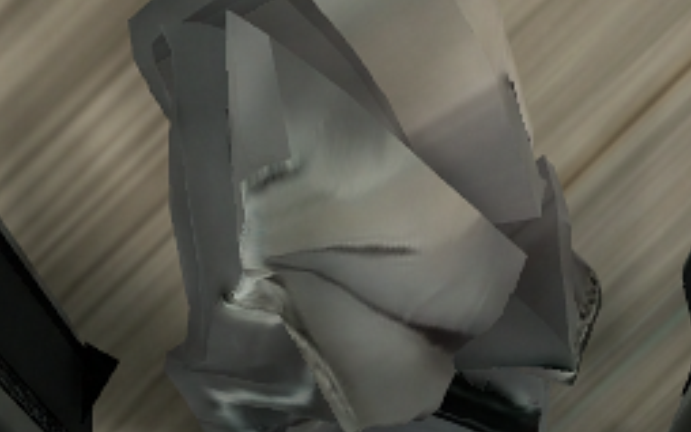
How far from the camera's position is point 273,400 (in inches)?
4.99

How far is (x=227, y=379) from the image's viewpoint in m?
0.122

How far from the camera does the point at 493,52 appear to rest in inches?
4.47

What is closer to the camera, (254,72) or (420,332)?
(254,72)

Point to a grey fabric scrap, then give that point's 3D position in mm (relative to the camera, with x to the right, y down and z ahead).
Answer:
(316, 335), at (-4, 17, 107)

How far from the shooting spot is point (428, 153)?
123 millimetres

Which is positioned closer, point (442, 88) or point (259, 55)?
point (259, 55)

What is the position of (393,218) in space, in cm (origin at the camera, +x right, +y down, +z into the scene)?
(0.6, 0.0, 9.2)

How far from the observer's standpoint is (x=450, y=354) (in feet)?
0.401

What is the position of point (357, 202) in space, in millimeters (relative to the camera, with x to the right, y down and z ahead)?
(1, -1, 82)

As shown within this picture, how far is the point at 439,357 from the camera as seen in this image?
0.393 ft

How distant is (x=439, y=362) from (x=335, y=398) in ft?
0.063

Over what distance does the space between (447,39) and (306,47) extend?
0.072 feet

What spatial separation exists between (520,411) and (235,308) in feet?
0.219

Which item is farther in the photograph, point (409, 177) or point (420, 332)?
point (420, 332)

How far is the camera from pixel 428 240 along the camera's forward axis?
3.86 inches

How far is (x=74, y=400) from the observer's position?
0.125 metres
